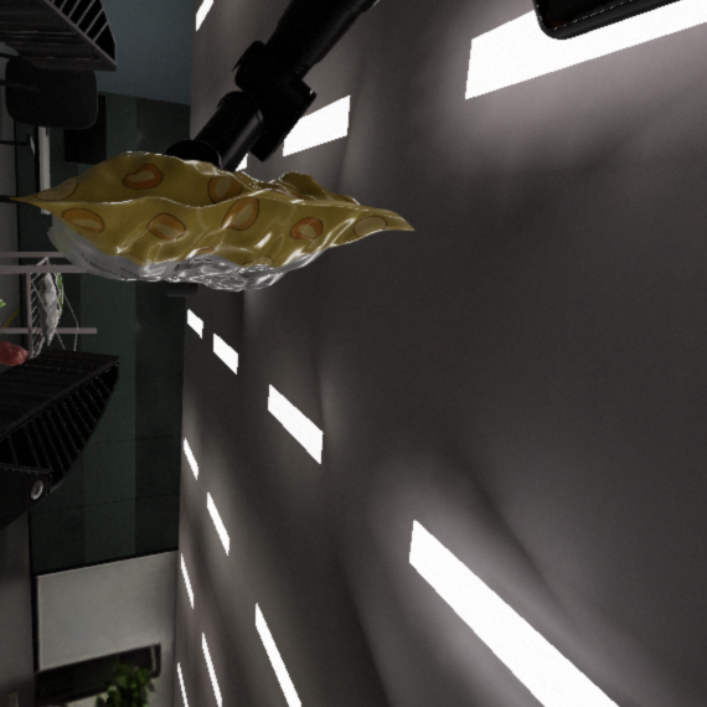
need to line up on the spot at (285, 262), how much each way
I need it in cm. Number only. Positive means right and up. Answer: [5.0, -1.9]
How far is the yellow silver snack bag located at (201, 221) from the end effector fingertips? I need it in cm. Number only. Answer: 5.3
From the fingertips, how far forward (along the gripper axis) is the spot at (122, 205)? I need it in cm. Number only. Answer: 2.6
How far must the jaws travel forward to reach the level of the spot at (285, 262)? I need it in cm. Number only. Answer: 10.5
